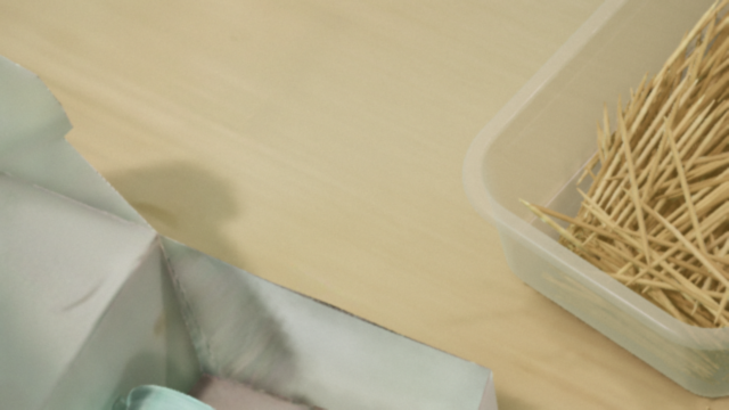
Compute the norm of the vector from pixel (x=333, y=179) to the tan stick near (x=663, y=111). 12.4 cm
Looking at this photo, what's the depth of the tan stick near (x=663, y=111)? 77.8 cm
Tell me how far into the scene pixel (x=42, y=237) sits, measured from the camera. 74.8 cm
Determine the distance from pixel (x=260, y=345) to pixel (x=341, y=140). 10.5 cm
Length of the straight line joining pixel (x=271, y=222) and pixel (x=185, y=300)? 6.8 cm
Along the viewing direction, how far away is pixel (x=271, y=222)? 81.6 cm
